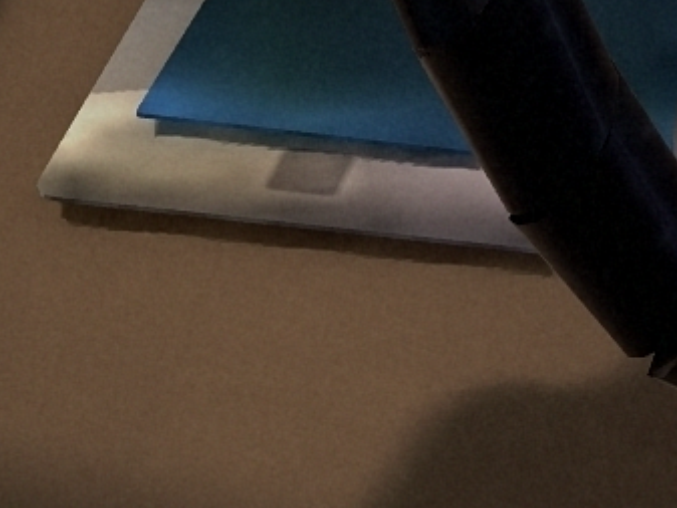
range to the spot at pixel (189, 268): 0.581 meters.
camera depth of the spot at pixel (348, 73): 0.600 meters.
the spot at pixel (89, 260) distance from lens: 0.583 meters.
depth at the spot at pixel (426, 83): 0.598 meters.
